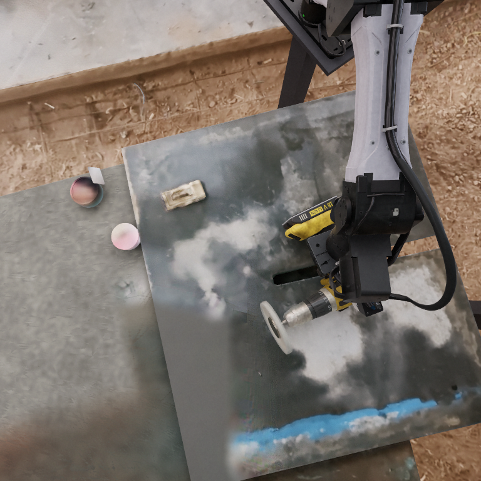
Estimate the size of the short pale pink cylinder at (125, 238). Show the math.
True size ≈ 5.4 cm
Edge pixels: (125, 222), (125, 249)
Size in the image = 249 − 222 = 27 px
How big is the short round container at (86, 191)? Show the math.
True size ≈ 7.4 cm
Edge pixels: (76, 202), (102, 176)
Size in the image = √((102 − 76)² + (202 − 176)²) = 37 px
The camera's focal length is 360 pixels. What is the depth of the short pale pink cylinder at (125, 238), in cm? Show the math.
Distance from the camera = focal length × true size / size in the image = 360 × 5.4 / 27 = 72.0 cm
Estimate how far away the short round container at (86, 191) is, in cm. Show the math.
Distance from the camera = focal length × true size / size in the image = 360 × 7.4 / 37 = 72.0 cm
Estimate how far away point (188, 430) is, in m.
0.67
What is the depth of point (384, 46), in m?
0.38
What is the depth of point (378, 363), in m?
0.67
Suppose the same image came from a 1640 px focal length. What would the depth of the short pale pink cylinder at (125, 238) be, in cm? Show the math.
Distance from the camera = focal length × true size / size in the image = 1640 × 5.4 / 27 = 328.0 cm
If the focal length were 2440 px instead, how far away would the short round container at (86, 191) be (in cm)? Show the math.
Distance from the camera = focal length × true size / size in the image = 2440 × 7.4 / 37 = 488.0 cm
